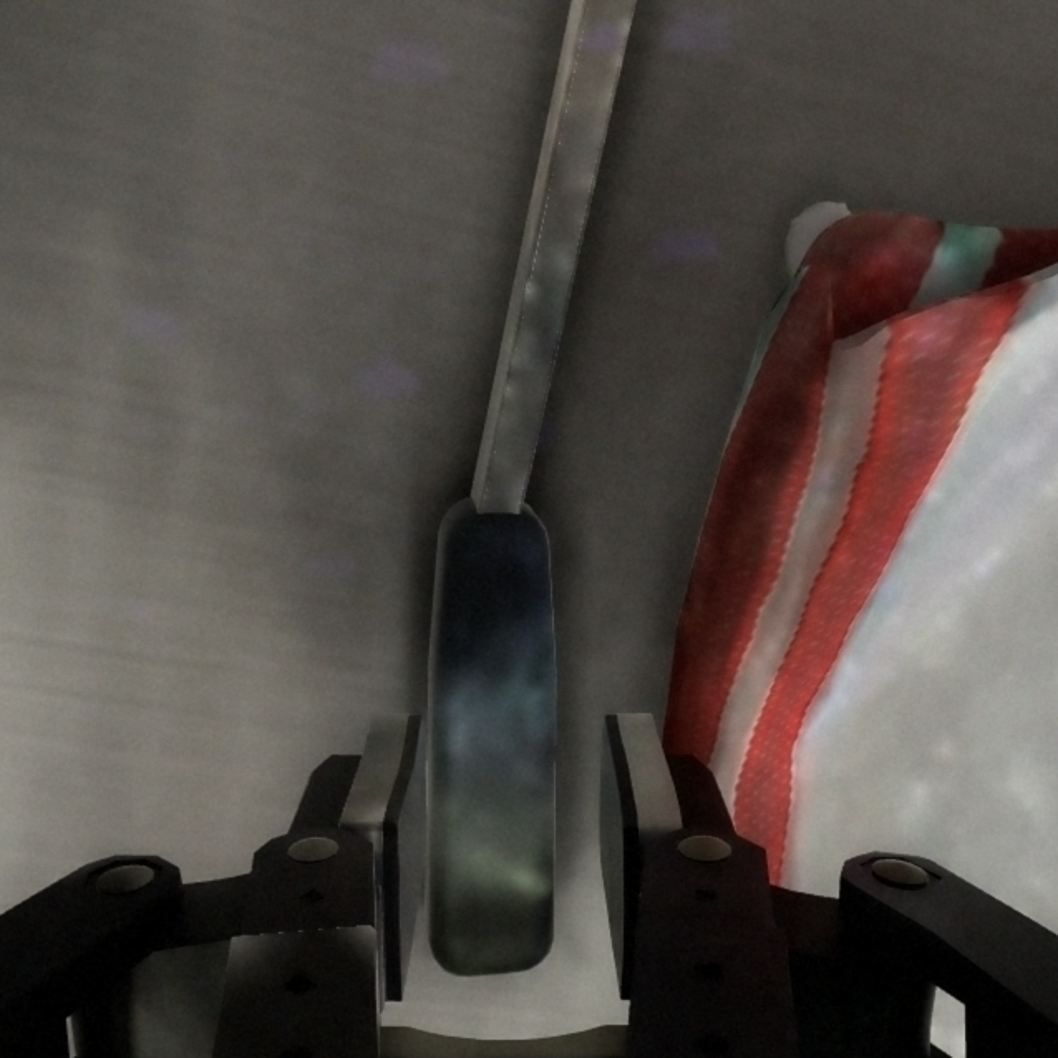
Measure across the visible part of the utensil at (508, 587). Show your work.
Actual size ≈ 12.6 cm
Edge pixels: (474, 976), (554, 83)
Size in pixels = √((554 - 474)² + (976 - 83)²) = 897 px
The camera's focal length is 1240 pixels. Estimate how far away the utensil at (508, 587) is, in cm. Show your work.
Distance = focal length · actual size / size in pixels = 1240 · 12.6 / 897 = 17.4 cm
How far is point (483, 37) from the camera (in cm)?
16.1
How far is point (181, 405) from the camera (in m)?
0.17
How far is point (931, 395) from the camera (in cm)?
13.2
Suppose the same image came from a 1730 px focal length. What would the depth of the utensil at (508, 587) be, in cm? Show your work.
Distance = focal length · actual size / size in pixels = 1730 · 12.6 / 897 = 24.3 cm
